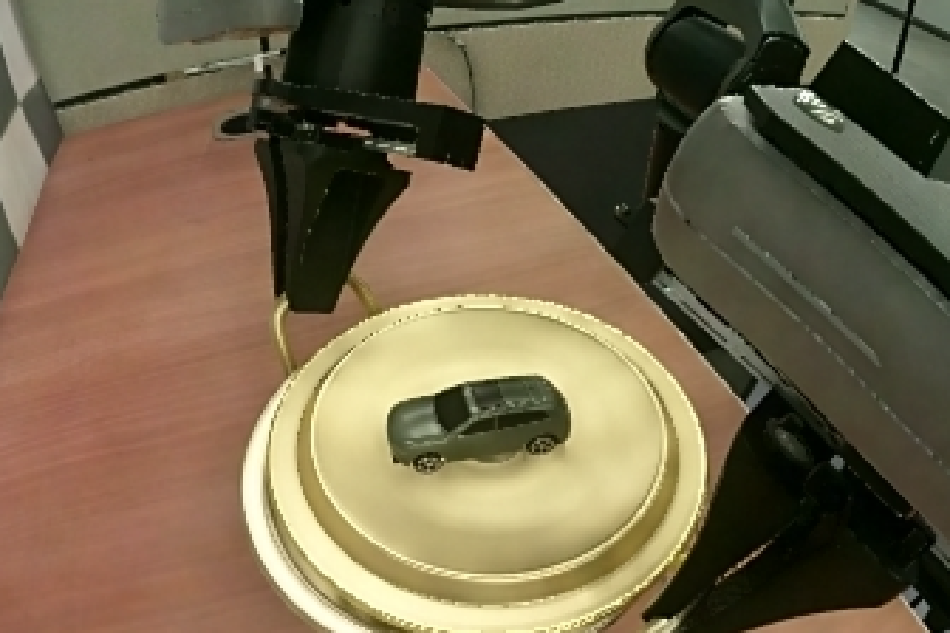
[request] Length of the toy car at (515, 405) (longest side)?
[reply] 0.06 meters.
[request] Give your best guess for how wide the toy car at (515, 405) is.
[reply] 0.03 meters.
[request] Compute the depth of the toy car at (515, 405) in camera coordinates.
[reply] 0.23 meters.
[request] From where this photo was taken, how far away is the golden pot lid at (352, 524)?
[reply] 0.20 meters.
